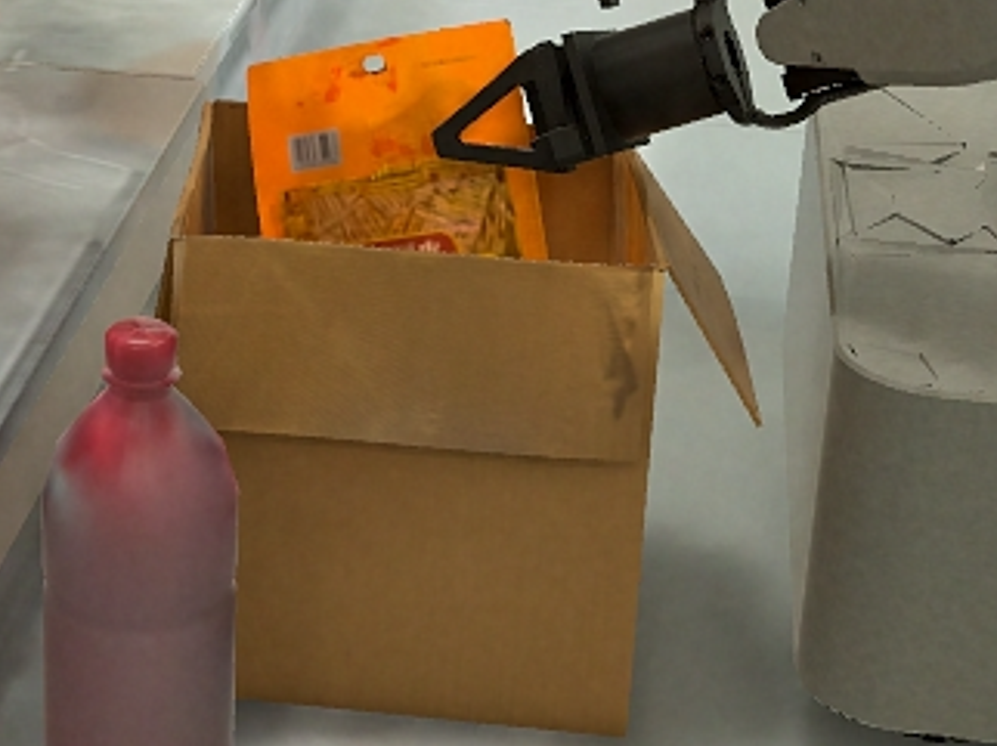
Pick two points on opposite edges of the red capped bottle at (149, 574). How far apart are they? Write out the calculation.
Physical span ≈ 8.5 cm
Endpoints: (44, 574), (235, 574)
Apparent span = 235 - 44 = 191 px
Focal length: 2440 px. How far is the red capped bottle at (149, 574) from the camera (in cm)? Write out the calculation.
Depth = focal length × physical span / apparent span = 2440 × 8.5 / 191 = 108.6 cm
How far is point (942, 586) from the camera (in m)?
1.192
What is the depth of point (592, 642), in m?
1.281
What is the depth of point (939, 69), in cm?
113.8
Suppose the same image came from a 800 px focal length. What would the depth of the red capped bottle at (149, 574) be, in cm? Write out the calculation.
Depth = focal length × physical span / apparent span = 800 × 8.5 / 191 = 35.6 cm
